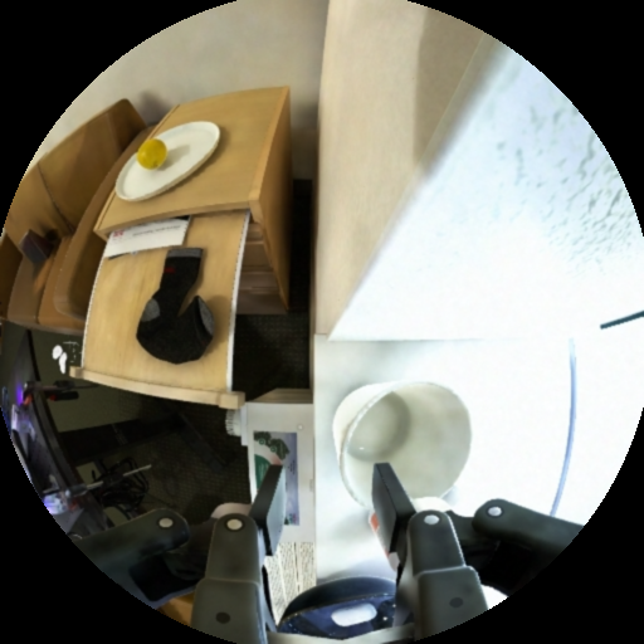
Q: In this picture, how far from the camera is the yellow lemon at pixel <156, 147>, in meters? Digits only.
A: 0.270
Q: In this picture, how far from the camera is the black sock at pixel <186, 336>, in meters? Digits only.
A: 0.288
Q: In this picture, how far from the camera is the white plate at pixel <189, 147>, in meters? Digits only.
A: 0.335
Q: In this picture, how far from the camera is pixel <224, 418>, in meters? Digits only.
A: 0.887
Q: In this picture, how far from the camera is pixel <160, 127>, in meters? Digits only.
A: 0.369
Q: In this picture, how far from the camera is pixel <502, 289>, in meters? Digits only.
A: 0.084
